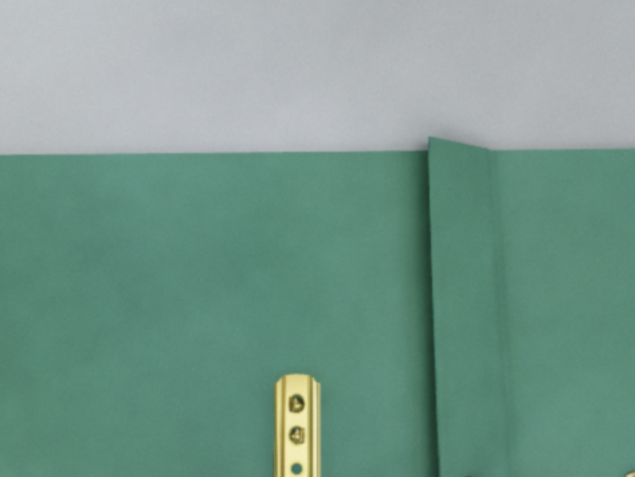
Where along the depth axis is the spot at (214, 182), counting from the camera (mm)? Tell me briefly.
Somewhere near 173 mm.
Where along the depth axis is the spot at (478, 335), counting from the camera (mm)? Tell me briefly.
Somewhere near 160 mm.
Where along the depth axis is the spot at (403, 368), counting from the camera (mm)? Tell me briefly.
Somewhere near 161 mm.
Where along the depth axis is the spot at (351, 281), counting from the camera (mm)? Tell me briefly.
Somewhere near 167 mm.
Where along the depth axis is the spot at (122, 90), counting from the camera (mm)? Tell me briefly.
Somewhere near 181 mm.
